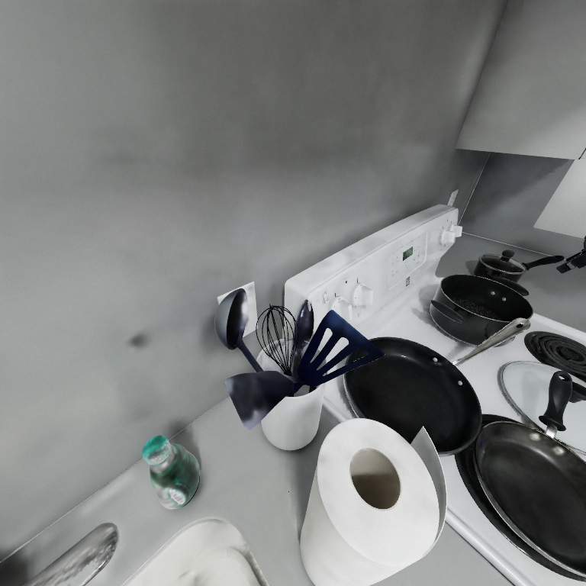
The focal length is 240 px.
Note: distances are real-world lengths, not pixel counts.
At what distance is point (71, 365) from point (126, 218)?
188mm

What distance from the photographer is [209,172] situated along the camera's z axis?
30.0cm

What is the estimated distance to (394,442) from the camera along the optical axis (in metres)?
0.213

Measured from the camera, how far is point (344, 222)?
1.774ft

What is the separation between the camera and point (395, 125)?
0.509 metres

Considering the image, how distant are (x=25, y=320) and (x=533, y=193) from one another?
1.706 m

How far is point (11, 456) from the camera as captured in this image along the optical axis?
0.289 metres

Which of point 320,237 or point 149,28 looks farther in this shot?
point 320,237

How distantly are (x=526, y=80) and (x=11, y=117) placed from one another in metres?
1.040

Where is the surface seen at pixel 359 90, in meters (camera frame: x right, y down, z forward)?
(0.108, -0.331, 0.400)

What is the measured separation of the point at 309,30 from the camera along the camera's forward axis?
0.303m

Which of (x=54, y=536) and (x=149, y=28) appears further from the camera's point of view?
(x=54, y=536)

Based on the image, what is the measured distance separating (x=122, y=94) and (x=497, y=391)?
843mm

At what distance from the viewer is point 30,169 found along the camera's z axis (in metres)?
0.202

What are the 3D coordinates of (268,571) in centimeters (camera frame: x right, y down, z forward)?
(-3.3, 38.4, 33.8)

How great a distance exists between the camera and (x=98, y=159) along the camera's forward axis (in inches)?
8.92

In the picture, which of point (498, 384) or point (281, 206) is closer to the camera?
point (281, 206)
